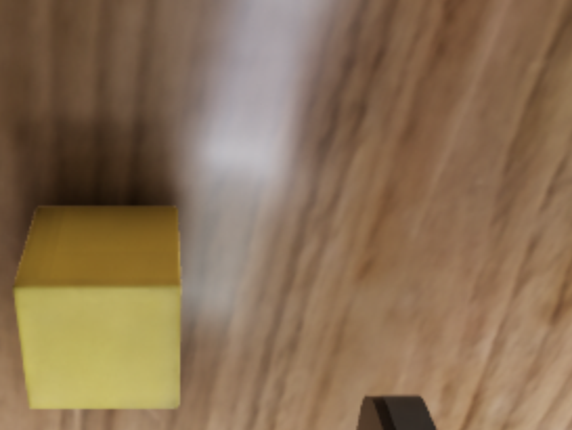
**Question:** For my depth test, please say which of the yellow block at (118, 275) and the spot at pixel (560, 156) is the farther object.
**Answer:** the spot at pixel (560, 156)

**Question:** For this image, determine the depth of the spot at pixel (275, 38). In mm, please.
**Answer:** roughly 122 millimetres

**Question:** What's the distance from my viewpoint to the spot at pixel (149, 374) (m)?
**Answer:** roughly 0.119 metres

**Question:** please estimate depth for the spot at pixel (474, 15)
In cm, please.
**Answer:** roughly 12.6 centimetres

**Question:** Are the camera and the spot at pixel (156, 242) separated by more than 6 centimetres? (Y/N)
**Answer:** Y

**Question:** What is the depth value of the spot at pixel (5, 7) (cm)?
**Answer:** roughly 11.3 centimetres

